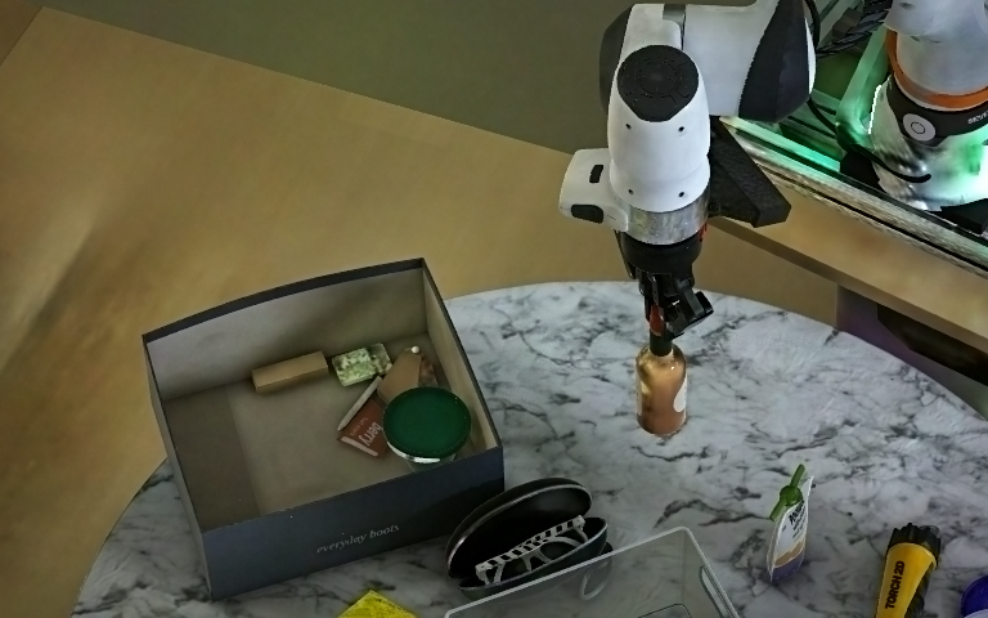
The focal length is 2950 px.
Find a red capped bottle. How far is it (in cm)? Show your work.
Pixel: (654, 417)
Opposite edges: (635, 381), (686, 381)
Apparent size = 686 - 635 = 51 px
Actual size: about 4.9 cm
Depth = focal length * actual size / apparent size = 2950 * 4.9 / 51 = 283.4 cm
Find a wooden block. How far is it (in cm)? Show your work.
Pixel: (281, 371)
Opposite edges: (253, 383), (326, 362)
Apparent size = sqrt((326 - 253)^2 + (383 - 362)^2) = 76 px
Actual size: about 8.0 cm
Depth = focal length * actual size / apparent size = 2950 * 8.0 / 76 = 310.5 cm
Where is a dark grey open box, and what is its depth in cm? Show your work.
Pixel: (327, 492)
Opposite edges: (171, 468), (475, 376)
Apparent size = sqrt((475 - 171)^2 + (468 - 376)^2) = 318 px
Actual size: about 32.7 cm
Depth = focal length * actual size / apparent size = 2950 * 32.7 / 318 = 303.3 cm
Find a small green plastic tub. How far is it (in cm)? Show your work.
Pixel: (422, 435)
Opposite edges: (385, 438), (469, 413)
Apparent size = sqrt((469 - 385)^2 + (438 - 413)^2) = 88 px
Actual size: about 8.9 cm
Depth = focal length * actual size / apparent size = 2950 * 8.9 / 88 = 298.4 cm
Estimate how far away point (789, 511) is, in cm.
285.7
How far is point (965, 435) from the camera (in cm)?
304.1
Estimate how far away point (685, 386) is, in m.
2.835
